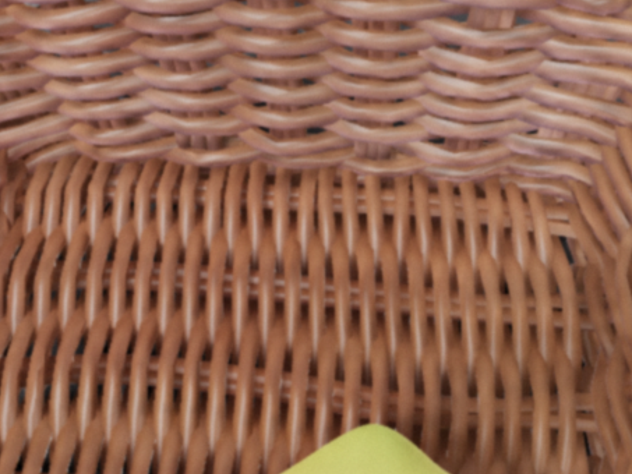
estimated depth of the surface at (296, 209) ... 6.9 inches
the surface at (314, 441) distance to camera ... 6.0 inches
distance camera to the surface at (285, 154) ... 6.8 inches
